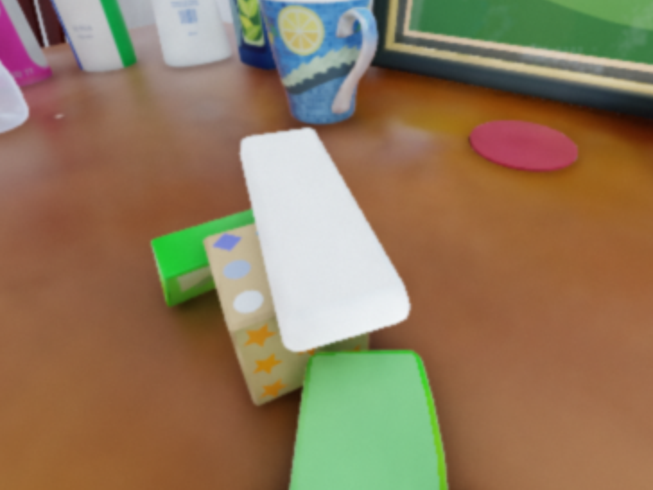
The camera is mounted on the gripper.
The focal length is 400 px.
Are the camera and the spot at pixel (151, 52) separated by more than 80 centimetres? (Y/N) -> N.
From where the camera is, is the white rectangular block seen at (332, 250) the more distant one compared to the red round coaster seen at (504, 137)? (Y/N) -> N.
Is the spot at pixel (485, 42) out past 80 centimetres from the camera? (Y/N) -> N.
The spot at pixel (85, 81) is how far from the spot at pixel (9, 429)? Answer in a sentence. -> The distance of the spot at pixel (9, 429) from the spot at pixel (85, 81) is about 43.4 centimetres.
whether the spot at pixel (234, 158) is farther from the viewer than the spot at pixel (201, 408)
(Y/N) -> Y.
the camera and the spot at pixel (9, 429) less than 9.4 centimetres apart? (Y/N) -> N.
